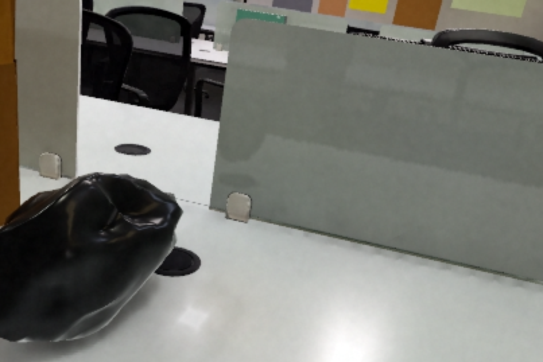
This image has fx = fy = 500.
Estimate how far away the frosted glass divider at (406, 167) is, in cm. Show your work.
True span ≈ 29.6 cm
Opposite edges: (394, 247), (425, 46)
Span in the image = √((425 − 394)² + (247 − 46)²) = 203 px
Distance = focal length × true span / span in the image = 500 × 29.6 / 203 = 72.9 cm
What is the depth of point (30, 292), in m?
0.427
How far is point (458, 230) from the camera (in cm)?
73.1
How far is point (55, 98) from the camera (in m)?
0.817
